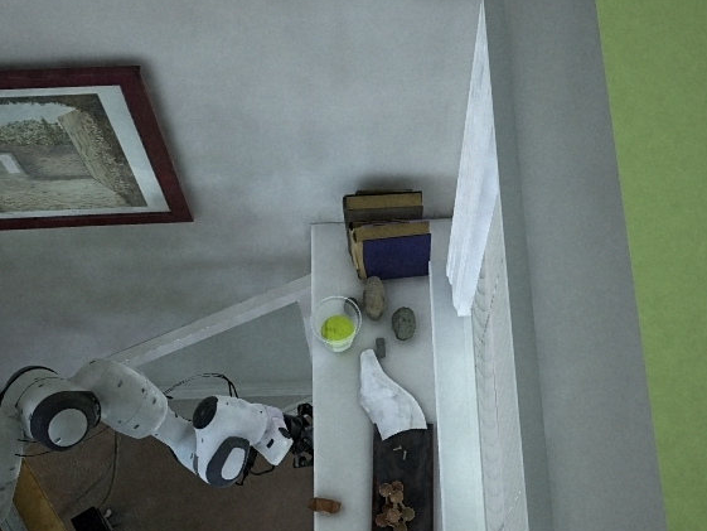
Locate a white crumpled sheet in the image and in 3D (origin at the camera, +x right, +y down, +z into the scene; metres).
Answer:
(392, 408), at (0.074, 0.267, 2.004)

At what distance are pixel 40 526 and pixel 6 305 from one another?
0.558 metres

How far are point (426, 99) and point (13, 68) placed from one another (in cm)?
65.5

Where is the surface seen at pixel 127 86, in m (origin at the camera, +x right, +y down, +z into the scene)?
(-0.350, -0.279, 1.669)

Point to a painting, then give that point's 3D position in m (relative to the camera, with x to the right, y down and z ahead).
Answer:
(68,134), at (-0.480, -0.222, 1.818)

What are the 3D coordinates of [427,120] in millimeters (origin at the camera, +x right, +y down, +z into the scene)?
(129, -251, 1835)

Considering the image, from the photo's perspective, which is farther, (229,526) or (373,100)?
(229,526)

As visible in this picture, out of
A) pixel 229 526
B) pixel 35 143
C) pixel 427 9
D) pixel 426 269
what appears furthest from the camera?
pixel 229 526

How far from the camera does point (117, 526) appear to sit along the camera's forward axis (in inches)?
125.41

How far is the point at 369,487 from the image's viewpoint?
2.000 meters

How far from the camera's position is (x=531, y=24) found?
1.063 metres

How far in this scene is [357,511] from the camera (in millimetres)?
1984

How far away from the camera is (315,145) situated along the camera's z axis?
1.911m

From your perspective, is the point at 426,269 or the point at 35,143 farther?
the point at 426,269

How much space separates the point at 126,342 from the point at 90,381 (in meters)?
0.946

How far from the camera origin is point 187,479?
3.231m

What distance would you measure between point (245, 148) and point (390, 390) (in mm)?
528

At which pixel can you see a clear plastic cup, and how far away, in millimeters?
(354,315), 2043 millimeters

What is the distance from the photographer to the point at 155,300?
259.5cm

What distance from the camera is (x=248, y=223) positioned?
2.207 m

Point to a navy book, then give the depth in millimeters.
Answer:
[403,252], 2044 millimeters
